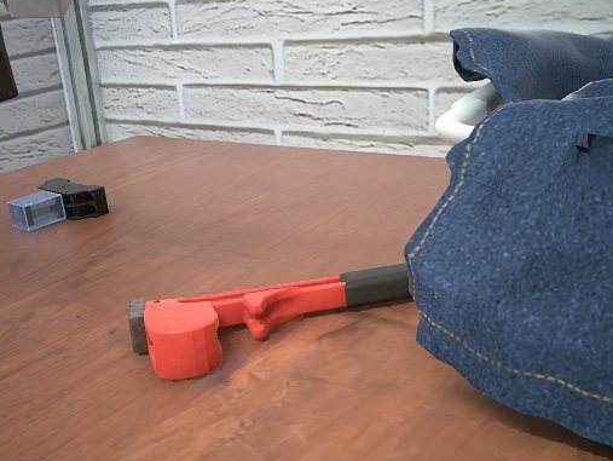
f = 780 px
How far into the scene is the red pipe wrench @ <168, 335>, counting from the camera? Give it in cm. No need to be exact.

Relative to the camera, the red pipe wrench @ <168, 335> sits at a depth of 35 centimetres.

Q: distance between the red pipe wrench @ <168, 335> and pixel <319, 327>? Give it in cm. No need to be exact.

Measured point to point, the red pipe wrench @ <168, 335> and pixel <319, 327> are 9 centimetres apart.

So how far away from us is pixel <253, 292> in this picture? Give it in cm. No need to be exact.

The distance from the camera to pixel <253, 292> comes out to 42 centimetres.

